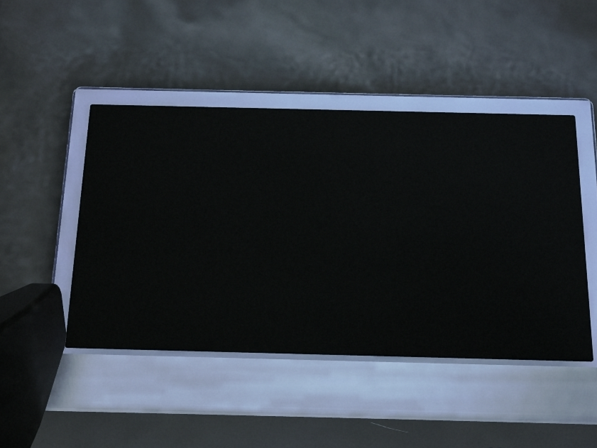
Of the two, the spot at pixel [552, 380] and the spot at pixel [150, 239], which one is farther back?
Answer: the spot at pixel [150, 239]
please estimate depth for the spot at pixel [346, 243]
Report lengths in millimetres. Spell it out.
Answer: two hundred forty-six millimetres
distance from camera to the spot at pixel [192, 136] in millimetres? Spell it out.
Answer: two hundred fifty-five millimetres
